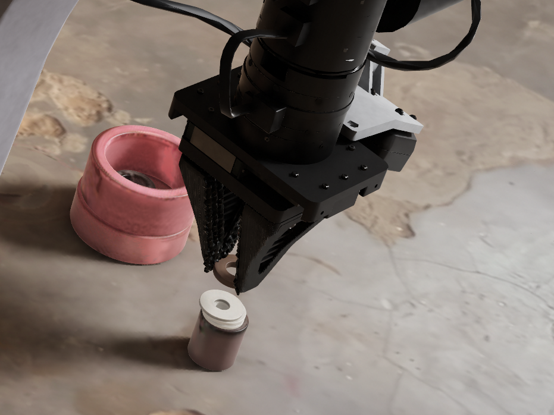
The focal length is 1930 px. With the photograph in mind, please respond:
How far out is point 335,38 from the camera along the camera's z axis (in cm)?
92.7

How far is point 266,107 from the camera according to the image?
947 mm

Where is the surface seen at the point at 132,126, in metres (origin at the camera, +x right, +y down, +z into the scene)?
(-0.086, -0.048, 1.149)

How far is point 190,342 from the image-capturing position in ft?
3.52

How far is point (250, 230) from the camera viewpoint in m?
0.99

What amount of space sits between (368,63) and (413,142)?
5.0 cm

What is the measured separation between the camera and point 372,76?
3.440ft

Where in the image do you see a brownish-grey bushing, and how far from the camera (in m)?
(221,353), 1.063 m

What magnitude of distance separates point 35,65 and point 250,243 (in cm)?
28.9

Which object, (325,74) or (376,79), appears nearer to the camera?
(325,74)

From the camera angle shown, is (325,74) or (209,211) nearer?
(325,74)

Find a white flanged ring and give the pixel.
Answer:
(222,316)

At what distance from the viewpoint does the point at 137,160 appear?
115.9 centimetres

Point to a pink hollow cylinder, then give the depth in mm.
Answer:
(99, 238), 1120 mm

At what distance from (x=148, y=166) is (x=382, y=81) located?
17.4 centimetres

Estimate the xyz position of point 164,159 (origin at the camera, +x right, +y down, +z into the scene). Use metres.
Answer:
(-0.067, -0.029, 1.156)

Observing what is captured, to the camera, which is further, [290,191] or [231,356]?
[231,356]

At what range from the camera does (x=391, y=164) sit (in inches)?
41.20

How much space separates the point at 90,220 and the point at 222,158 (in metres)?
0.17

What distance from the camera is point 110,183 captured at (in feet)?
3.62
